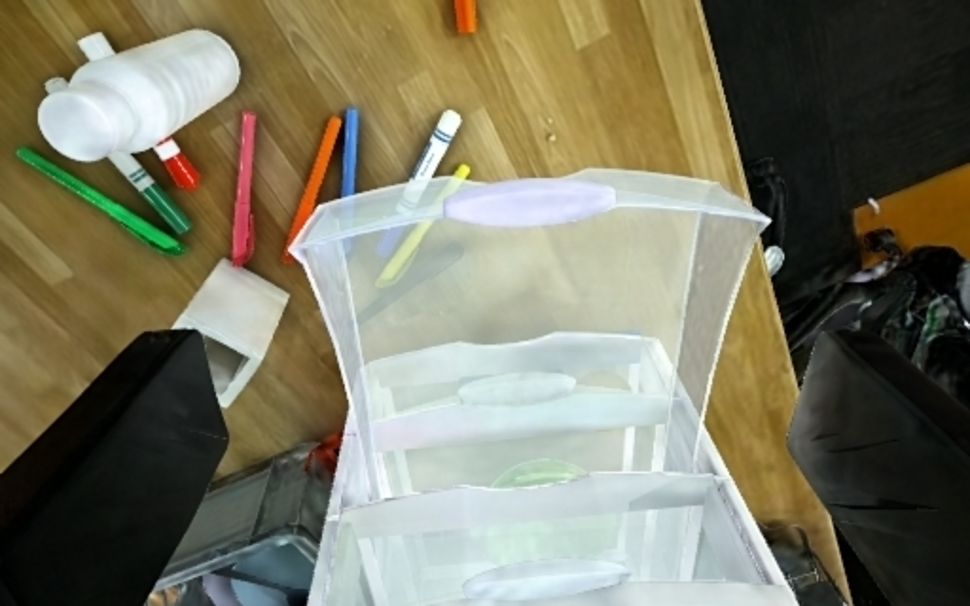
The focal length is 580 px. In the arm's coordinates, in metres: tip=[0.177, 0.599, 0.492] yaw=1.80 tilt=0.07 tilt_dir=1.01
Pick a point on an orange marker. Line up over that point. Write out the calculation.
Orange marker: pixel (324, 146)
Going straight down, the gripper lands at: (460, 37)
Error right in the picture: about -0.109 m
Error up in the picture: about -0.078 m
Picture right, in the arm's axes = (cos(yaw), sin(yaw)) = (cos(1.80), sin(1.80)) = (-0.227, 0.974)
Picture up, in the arm's axes = (-sin(yaw), cos(yaw)) = (-0.974, -0.227)
Move = error right * picture right + error up * picture up = -0.109 * (-0.227, 0.974) + (-0.078) * (-0.974, -0.227) = (0.101, -0.088) m
Goal = tip + move = (0.177, 0.599) + (0.101, -0.088) = (0.278, 0.511) m
Length of the move = sqrt(0.101^2 + (-0.088)^2) = 0.134 m
Lined up already (within 0.02 m)? 0.134 >= 0.02, so no
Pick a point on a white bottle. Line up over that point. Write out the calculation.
White bottle: pixel (150, 84)
Going straight down, the gripper lands at: (460, 37)
Error right in the picture: about -0.168 m
Error up in the picture: about -0.007 m
Picture right, in the arm's axes = (cos(yaw), sin(yaw)) = (cos(1.80), sin(1.80)) = (-0.227, 0.974)
Picture up, in the arm's axes = (-sin(yaw), cos(yaw)) = (-0.974, -0.227)
Move = error right * picture right + error up * picture up = -0.168 * (-0.227, 0.974) + (-0.007) * (-0.974, -0.227) = (0.045, -0.162) m
Goal = tip + move = (0.177, 0.599) + (0.045, -0.162) = (0.222, 0.437) m
Length of the move = sqrt(0.045^2 + (-0.162)^2) = 0.168 m
Lined up already (within 0.02 m)? 0.168 >= 0.02, so no
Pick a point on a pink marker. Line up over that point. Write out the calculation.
Pink marker: pixel (245, 144)
Going straight down, the gripper lands at: (460, 37)
Error right in the picture: about -0.170 m
Error up in the picture: about -0.075 m
Picture right, in the arm's axes = (cos(yaw), sin(yaw)) = (cos(1.80), sin(1.80)) = (-0.227, 0.974)
Picture up, in the arm's axes = (-sin(yaw), cos(yaw)) = (-0.974, -0.227)
Move = error right * picture right + error up * picture up = -0.170 * (-0.227, 0.974) + (-0.075) * (-0.974, -0.227) = (0.112, -0.149) m
Goal = tip + move = (0.177, 0.599) + (0.112, -0.149) = (0.289, 0.450) m
Length of the move = sqrt(0.112^2 + (-0.149)^2) = 0.186 m
Lined up already (within 0.02 m)? 0.186 >= 0.02, so no
